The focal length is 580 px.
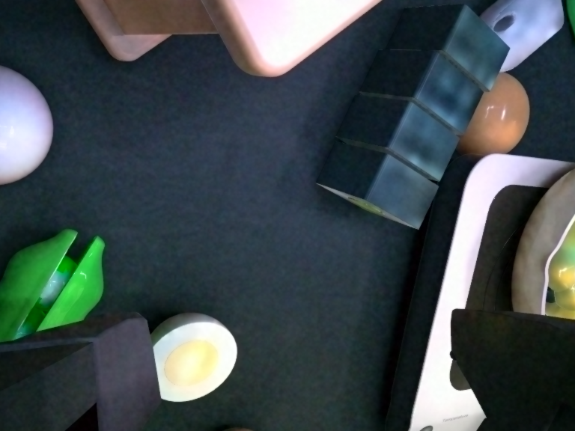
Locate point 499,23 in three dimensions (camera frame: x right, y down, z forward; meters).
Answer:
(0.107, -0.097, 0.300)

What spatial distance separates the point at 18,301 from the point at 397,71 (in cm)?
17.8

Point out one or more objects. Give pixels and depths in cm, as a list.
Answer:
- white egg [12, 120]: 17.2 cm
- sushi slice [357, 170]: 25.4 cm

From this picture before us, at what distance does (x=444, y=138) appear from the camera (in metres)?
0.259

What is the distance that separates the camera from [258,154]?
0.253m

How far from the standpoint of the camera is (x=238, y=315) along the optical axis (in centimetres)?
26.9

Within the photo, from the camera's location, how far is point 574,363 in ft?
0.248

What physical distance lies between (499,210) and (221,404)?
16.8 cm

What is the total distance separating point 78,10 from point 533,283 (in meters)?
0.234

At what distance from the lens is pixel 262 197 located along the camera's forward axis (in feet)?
0.853

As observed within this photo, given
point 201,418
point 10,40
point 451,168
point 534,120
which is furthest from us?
point 534,120

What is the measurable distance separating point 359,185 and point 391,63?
59mm

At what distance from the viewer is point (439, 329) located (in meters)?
0.297

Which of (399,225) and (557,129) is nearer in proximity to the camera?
(399,225)

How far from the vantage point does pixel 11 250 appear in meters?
0.207

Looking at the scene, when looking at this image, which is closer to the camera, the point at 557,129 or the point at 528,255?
the point at 528,255

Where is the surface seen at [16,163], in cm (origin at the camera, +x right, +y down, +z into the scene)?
(-8.4, -1.6, 17.9)

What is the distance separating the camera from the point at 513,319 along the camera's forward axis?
0.089 metres
